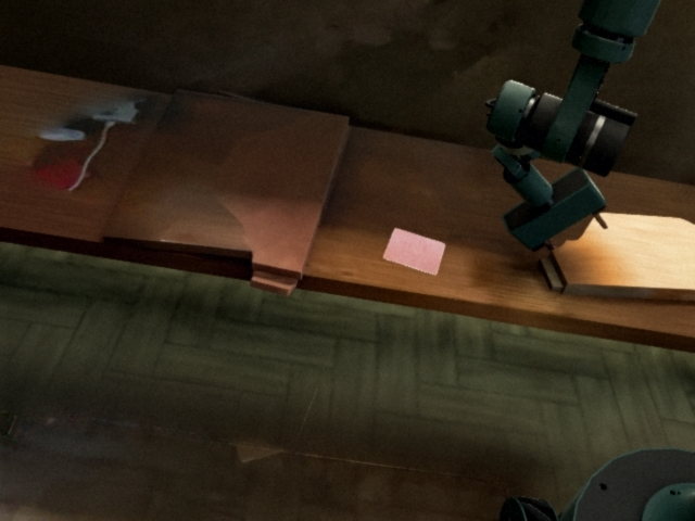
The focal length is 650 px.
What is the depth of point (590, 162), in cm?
66.4
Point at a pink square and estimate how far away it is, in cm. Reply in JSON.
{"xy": [411, 243], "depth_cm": 116.4}
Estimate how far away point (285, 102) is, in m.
1.41
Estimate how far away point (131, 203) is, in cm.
109.7
